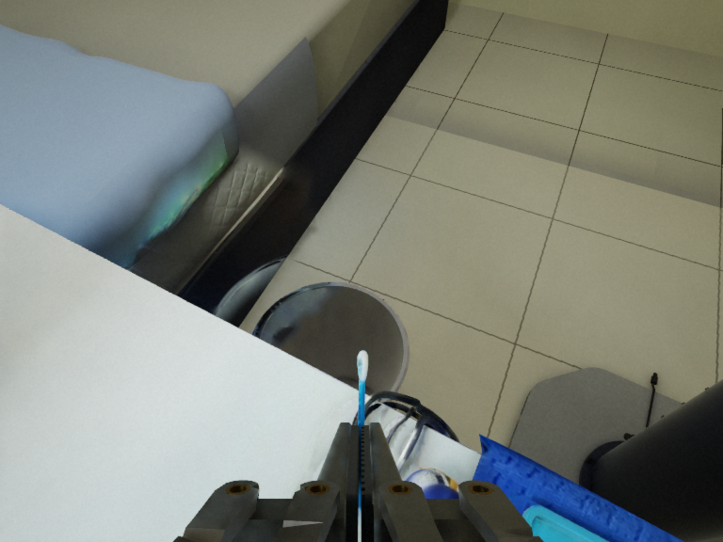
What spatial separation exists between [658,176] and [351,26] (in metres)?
1.067

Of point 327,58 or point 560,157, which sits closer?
point 327,58

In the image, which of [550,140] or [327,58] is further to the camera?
[550,140]

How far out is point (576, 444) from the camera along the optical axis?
3.221 feet

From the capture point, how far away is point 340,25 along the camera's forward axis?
1.106m

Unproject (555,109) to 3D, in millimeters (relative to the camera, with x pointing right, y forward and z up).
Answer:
(702, 1695, 583)

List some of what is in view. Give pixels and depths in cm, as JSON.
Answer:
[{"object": "dark cables", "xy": [421, 422], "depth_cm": 26.4}]

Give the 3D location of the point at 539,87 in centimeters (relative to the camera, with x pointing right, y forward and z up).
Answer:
(67.5, 177.6, 69.6)

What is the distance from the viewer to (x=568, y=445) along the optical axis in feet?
3.217

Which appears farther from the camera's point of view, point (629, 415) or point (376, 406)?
point (629, 415)

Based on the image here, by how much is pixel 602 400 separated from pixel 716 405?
0.462 meters

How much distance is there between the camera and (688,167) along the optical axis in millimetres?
1513

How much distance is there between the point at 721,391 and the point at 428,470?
1.873 feet

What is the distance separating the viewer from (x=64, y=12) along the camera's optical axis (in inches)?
40.97

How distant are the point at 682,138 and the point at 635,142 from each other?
0.547 ft

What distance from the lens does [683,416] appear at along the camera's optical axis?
66.7cm

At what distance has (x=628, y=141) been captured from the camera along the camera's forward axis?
159.0cm

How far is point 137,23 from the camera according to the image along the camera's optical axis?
1.012 metres
